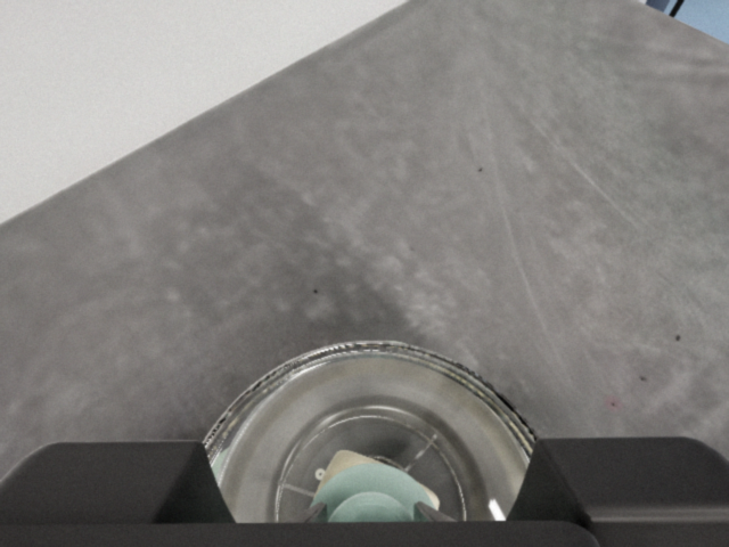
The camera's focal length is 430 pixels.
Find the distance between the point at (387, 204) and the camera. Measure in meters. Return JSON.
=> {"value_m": 0.451}
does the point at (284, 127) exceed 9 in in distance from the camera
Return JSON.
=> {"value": true}
